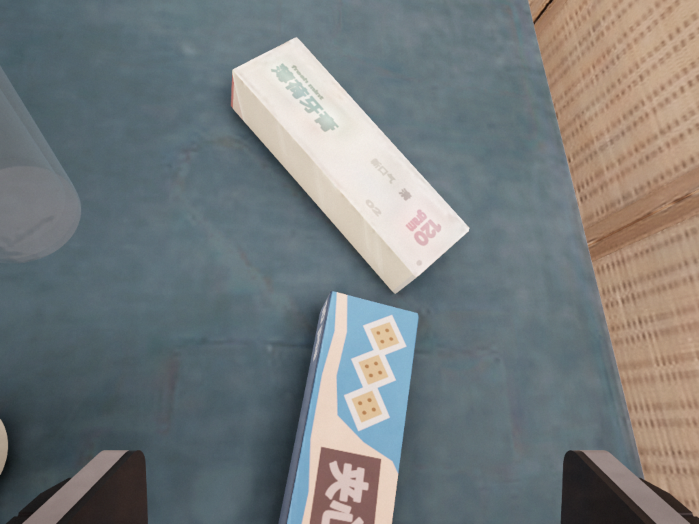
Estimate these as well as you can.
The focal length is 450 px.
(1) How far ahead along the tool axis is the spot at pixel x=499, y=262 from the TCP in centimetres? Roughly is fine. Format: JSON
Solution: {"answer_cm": 26}
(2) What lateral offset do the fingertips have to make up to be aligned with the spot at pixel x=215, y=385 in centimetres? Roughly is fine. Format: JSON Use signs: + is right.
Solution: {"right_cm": -8}
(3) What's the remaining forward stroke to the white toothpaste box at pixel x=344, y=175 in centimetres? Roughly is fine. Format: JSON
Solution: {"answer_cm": 21}
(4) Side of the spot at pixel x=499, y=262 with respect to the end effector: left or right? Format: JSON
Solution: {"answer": "right"}
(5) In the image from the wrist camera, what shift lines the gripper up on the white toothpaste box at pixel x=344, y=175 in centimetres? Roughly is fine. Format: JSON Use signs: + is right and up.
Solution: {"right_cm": 0, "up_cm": 9}
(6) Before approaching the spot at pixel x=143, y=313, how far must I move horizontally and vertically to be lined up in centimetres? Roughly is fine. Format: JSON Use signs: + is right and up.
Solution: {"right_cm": -13, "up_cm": 0}
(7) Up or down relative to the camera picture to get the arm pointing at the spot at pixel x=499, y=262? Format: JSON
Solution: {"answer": "up"}
